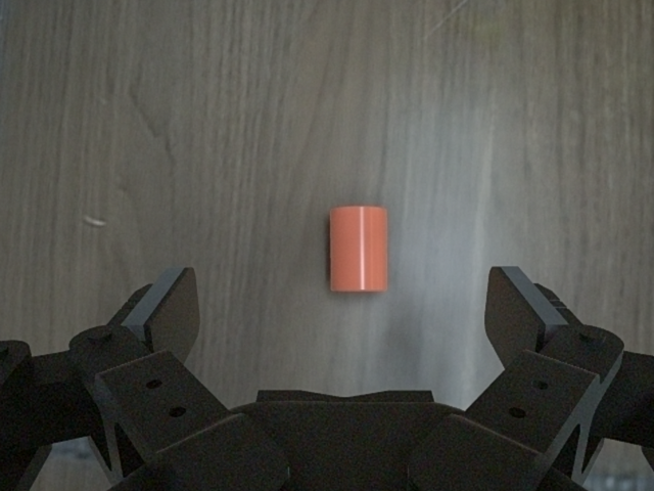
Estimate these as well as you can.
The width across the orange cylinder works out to 0.024 m.
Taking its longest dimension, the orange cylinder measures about 0.036 m.
